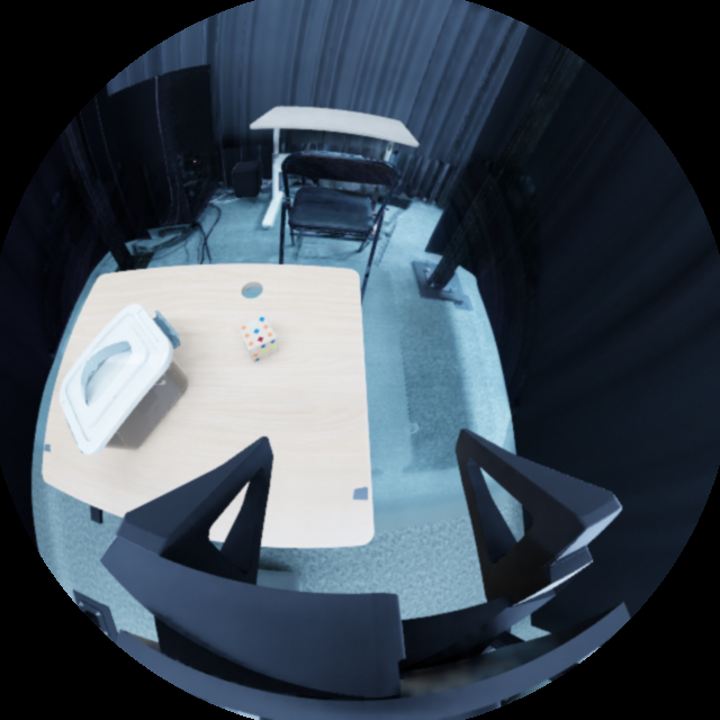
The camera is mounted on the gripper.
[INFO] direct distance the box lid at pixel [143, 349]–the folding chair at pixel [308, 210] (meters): 0.888
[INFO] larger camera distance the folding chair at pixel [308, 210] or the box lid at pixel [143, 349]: folding chair
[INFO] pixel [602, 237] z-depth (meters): 0.551
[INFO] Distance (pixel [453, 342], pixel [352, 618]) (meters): 1.416
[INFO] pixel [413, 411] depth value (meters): 1.128
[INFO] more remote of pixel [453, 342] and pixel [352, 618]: pixel [453, 342]
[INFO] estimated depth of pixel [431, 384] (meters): 1.205
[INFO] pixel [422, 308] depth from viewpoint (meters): 1.397
